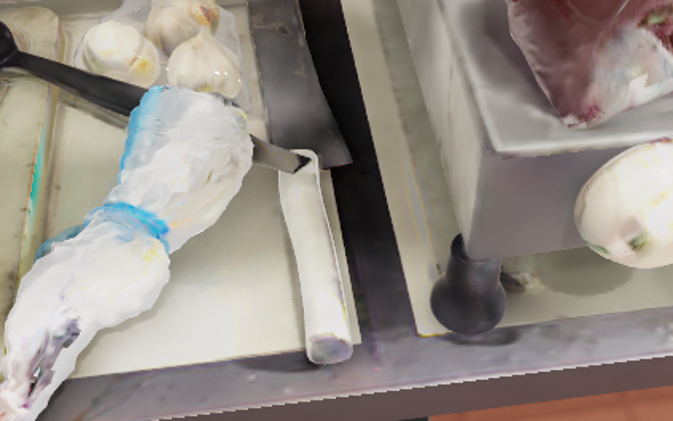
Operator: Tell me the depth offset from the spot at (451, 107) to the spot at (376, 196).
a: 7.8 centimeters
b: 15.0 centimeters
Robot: a
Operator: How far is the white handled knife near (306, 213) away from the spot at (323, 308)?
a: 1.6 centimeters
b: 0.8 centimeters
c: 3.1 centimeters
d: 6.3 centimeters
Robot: d
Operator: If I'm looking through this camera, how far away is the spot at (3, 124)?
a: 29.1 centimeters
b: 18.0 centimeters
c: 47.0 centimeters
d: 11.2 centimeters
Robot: c
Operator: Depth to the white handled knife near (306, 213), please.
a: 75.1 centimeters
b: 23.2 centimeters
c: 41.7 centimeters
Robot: c
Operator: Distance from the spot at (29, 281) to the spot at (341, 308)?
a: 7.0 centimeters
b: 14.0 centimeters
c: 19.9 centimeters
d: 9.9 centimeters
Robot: b
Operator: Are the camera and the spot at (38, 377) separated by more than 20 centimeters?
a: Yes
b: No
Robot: a
